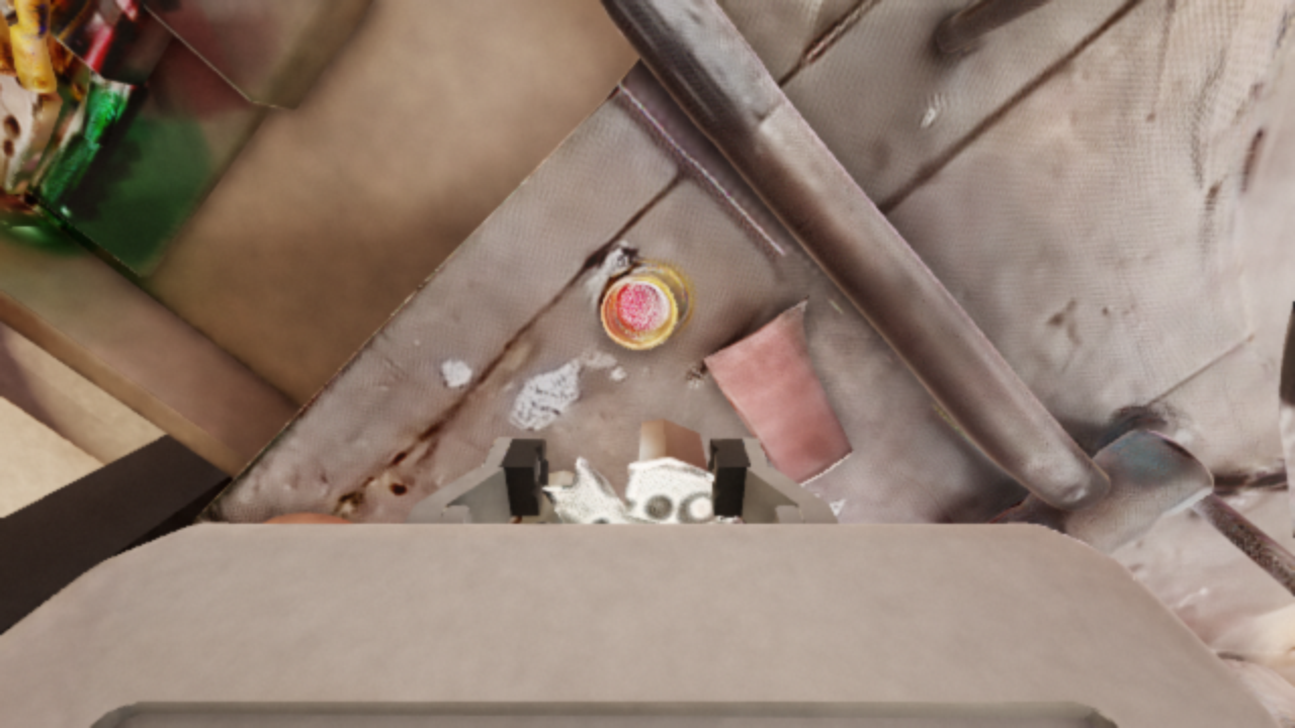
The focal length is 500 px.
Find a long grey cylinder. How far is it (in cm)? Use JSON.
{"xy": [848, 235], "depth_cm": 19.0}
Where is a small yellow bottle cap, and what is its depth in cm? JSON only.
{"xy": [646, 316], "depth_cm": 22.4}
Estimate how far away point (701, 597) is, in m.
0.088
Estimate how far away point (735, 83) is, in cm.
17.3
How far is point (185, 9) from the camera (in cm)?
24.6
